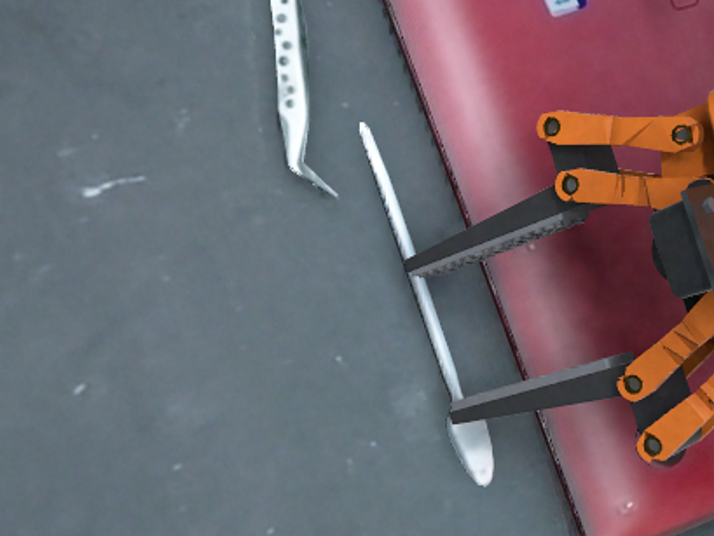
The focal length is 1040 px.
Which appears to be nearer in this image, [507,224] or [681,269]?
[681,269]

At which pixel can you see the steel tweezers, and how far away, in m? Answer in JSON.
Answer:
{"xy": [287, 9], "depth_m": 0.398}

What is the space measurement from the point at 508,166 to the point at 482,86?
3.2cm

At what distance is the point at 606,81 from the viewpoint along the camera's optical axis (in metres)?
0.40

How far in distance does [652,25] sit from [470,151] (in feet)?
0.30

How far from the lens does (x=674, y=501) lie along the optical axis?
37.8 centimetres

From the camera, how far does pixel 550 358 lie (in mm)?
382

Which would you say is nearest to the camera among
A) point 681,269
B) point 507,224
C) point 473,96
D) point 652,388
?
point 681,269

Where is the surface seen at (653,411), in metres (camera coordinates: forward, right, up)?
(0.314, 0.090, -0.043)

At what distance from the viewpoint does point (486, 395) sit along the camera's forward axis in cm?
35.2

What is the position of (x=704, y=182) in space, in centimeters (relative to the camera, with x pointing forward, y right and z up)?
(29.4, 9.8, 2.4)

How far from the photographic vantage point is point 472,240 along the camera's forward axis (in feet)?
1.15

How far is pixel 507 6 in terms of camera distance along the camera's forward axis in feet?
1.31

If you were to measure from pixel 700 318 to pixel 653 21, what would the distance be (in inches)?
6.21

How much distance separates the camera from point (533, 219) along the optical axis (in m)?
0.34

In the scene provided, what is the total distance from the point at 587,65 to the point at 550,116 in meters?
0.09

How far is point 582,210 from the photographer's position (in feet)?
1.11

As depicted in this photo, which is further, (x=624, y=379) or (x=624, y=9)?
(x=624, y=9)
